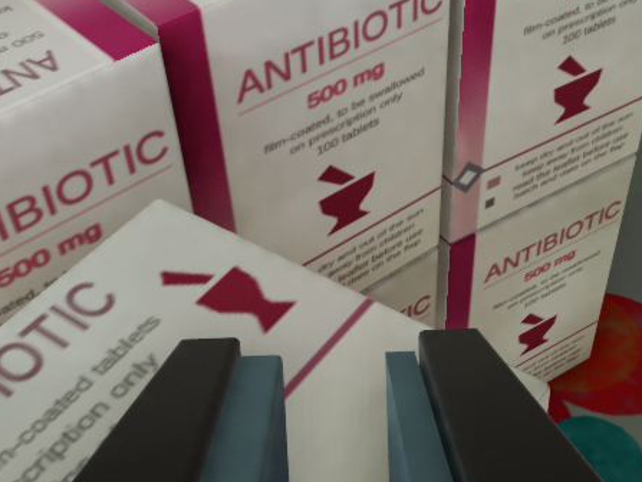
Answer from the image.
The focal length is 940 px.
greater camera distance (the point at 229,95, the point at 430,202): The point at 430,202
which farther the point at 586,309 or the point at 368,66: The point at 586,309
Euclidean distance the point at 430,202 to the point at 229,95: 7.7 centimetres
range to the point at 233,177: 18.9 centimetres
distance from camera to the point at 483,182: 24.3 centimetres
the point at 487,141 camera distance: 23.3 centimetres
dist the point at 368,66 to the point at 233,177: 3.7 centimetres
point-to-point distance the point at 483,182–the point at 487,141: 1.3 centimetres
